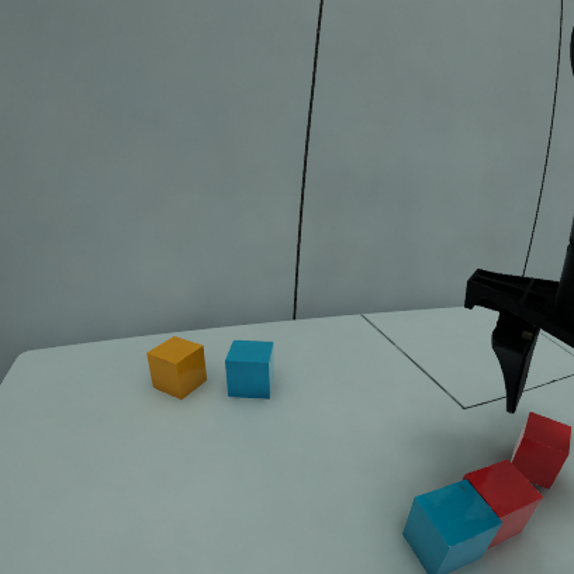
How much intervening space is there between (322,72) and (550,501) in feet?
1.578

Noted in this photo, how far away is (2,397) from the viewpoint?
0.332m

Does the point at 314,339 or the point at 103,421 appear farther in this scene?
the point at 314,339

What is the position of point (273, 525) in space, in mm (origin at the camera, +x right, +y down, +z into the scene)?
(-13, 149, 214)

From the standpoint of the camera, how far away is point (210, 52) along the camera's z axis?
1.225 ft

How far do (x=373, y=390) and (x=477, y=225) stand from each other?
12.92 inches

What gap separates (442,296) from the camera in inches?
21.99

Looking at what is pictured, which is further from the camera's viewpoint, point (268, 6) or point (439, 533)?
point (268, 6)

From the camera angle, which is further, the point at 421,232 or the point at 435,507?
the point at 421,232

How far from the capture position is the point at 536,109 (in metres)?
0.482

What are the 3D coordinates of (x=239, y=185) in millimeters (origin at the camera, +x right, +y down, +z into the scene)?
(-55, -116, 435)

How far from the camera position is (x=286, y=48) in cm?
39.0

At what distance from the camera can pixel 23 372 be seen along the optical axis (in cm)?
37.9

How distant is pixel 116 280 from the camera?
1.420ft

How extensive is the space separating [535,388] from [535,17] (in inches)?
22.12

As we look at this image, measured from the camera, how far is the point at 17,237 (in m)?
0.382

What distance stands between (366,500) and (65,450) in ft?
0.803

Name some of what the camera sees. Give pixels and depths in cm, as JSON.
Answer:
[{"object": "orange block", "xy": [179, 367], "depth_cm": 33.3}, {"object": "blue block", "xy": [438, 521], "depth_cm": 17.0}, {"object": "red block", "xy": [545, 457], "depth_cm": 22.0}]
